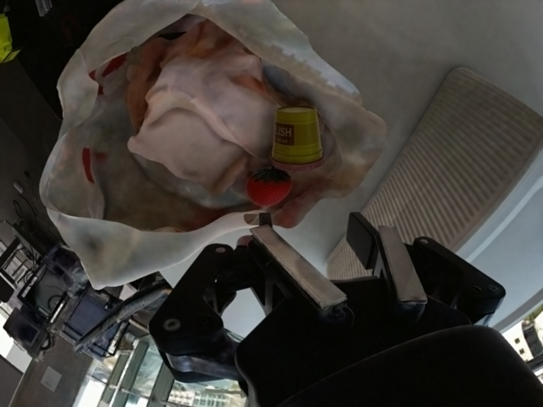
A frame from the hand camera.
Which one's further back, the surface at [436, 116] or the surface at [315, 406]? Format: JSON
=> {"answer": "surface at [436, 116]"}
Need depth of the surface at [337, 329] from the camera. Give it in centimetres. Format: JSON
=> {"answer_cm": 6.5}
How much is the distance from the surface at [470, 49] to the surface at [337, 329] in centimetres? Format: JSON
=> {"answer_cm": 32.5}
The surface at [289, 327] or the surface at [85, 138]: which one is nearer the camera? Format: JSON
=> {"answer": "surface at [289, 327]"}
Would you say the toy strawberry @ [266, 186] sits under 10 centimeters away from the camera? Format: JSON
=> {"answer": false}
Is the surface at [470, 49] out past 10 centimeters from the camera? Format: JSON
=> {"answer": true}
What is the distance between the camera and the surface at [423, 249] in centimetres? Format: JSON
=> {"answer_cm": 11.4}
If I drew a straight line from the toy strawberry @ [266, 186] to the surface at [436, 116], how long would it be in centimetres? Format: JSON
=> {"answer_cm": 20.5}
